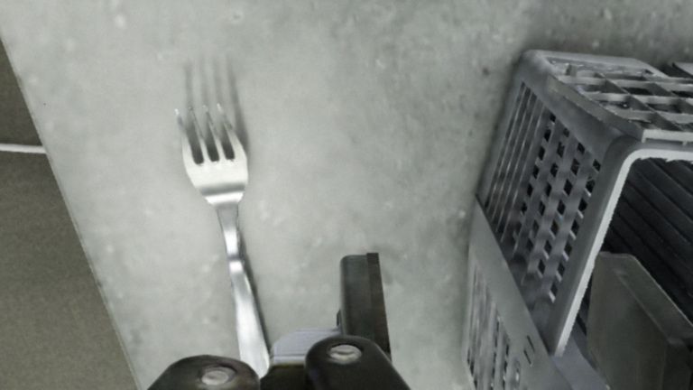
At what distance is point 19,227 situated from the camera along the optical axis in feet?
4.49

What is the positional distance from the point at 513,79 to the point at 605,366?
0.597 feet

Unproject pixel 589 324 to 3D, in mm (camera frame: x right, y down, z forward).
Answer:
(50, 26, 170)

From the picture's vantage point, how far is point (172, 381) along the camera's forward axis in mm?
115

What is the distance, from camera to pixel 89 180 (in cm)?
33.2

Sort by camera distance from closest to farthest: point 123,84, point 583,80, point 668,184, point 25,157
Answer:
point 583,80 → point 668,184 → point 123,84 → point 25,157

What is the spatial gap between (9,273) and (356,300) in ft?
4.54

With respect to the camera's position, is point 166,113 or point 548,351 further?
point 166,113

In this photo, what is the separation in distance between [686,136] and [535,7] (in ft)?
0.38

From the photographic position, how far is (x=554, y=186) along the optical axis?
262 millimetres

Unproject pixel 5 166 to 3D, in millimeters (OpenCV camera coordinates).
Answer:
(-541, -45, 1325)

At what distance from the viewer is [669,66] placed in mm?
327

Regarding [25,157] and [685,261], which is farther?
[25,157]

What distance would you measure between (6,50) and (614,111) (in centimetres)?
21.7

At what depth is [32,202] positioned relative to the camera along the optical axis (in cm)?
135.3

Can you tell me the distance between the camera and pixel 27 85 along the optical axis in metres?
0.32

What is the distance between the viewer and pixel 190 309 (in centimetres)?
35.9
